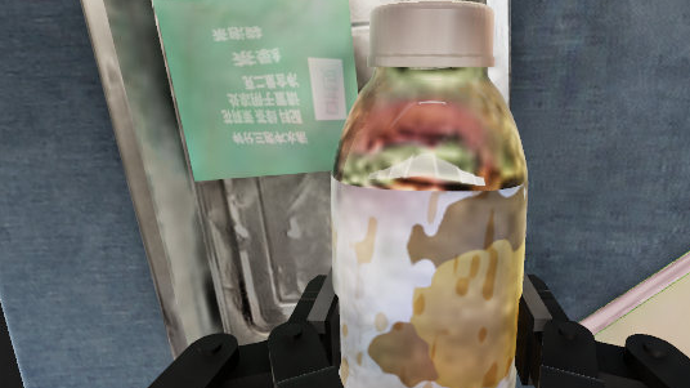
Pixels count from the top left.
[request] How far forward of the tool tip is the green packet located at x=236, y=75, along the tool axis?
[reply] It's 6.4 centimeters.
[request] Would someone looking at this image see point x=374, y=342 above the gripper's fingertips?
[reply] No.
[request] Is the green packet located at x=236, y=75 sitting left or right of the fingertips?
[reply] The answer is left.
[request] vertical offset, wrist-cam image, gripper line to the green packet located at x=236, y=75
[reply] 7.2 centimeters up.
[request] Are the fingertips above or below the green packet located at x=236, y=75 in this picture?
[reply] In the picture, the fingertips are below the green packet located at x=236, y=75.
